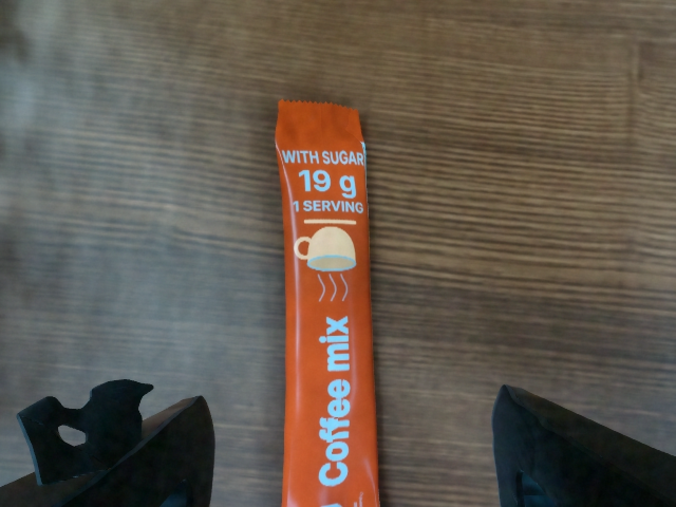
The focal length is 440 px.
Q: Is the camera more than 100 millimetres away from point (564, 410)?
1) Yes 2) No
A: 2
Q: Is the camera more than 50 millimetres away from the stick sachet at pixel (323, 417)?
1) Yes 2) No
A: 1
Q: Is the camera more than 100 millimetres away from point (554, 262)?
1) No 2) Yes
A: 2
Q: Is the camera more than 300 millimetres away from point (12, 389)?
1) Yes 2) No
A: 2
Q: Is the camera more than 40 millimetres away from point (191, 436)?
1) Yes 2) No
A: 1
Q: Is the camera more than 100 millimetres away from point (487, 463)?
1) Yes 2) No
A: 1
